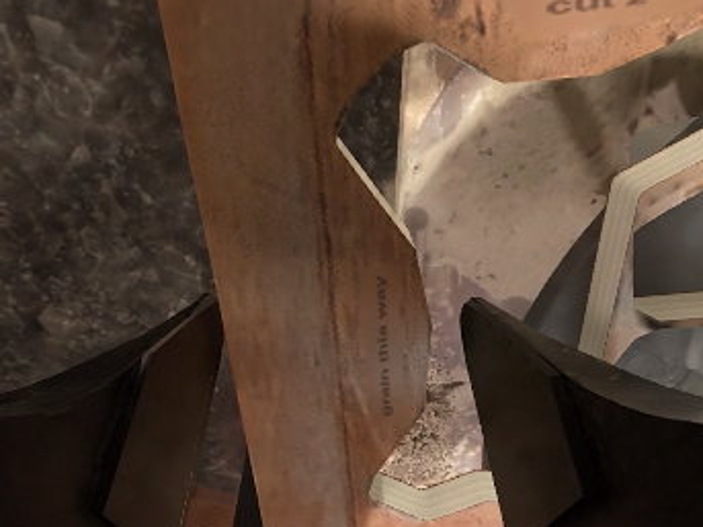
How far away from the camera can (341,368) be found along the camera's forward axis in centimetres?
14.1

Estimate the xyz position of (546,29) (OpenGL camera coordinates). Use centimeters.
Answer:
(4.0, 5.0, -10.2)

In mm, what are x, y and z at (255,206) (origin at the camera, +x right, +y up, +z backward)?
(-24, 14, -117)

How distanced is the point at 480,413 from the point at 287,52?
104mm

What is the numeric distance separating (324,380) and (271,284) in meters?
0.035

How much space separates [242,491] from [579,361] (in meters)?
0.432

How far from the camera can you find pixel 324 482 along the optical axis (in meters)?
0.163

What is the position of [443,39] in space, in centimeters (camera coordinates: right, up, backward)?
(1.9, 4.8, -10.2)

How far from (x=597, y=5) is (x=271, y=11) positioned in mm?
67

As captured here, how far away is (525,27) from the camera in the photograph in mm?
101

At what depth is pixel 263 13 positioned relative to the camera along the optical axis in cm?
9.7

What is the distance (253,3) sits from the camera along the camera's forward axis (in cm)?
9.6

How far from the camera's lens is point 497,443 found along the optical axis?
123 mm

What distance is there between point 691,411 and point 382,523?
5.19 inches

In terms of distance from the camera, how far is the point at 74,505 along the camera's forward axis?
72mm

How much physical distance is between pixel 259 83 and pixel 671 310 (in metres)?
0.129

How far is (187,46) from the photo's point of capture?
0.099 meters

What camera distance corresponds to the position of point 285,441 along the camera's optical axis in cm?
15.4
